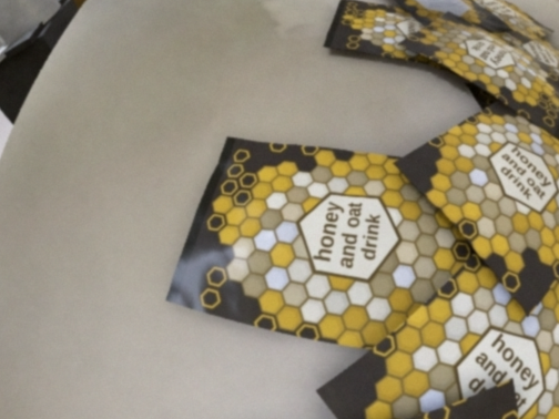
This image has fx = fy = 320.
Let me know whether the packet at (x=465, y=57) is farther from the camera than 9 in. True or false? false
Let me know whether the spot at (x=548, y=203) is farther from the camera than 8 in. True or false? false
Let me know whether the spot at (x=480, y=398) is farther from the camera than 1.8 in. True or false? true
